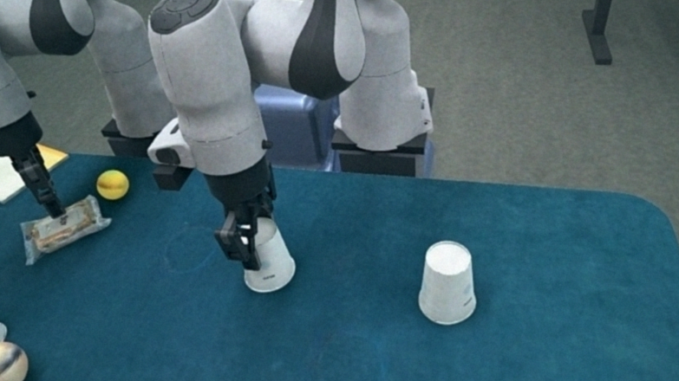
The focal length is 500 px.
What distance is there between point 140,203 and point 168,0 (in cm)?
48.4

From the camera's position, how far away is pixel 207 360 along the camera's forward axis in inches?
24.45

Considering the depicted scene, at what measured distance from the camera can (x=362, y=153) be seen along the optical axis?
0.900m

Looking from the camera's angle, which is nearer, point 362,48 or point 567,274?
point 362,48

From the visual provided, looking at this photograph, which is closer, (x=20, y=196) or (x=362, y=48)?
(x=362, y=48)

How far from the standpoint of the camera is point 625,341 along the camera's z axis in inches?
22.75

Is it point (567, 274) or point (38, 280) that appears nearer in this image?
point (567, 274)

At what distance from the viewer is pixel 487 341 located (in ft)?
1.960

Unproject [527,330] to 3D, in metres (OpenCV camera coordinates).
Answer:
(0.226, 0.168, 0.602)

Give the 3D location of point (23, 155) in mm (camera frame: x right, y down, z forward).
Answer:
(-446, -50, 700)

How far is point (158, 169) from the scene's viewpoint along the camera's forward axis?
56.2 cm

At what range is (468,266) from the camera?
57.8cm

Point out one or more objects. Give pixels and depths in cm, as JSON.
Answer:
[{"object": "snack packet", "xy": [46, 236], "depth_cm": 79.0}]

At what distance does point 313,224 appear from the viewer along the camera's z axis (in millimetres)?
776

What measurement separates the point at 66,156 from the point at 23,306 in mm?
368

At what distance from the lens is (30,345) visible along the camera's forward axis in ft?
2.192

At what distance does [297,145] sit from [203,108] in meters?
0.591

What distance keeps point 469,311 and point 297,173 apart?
1.275ft
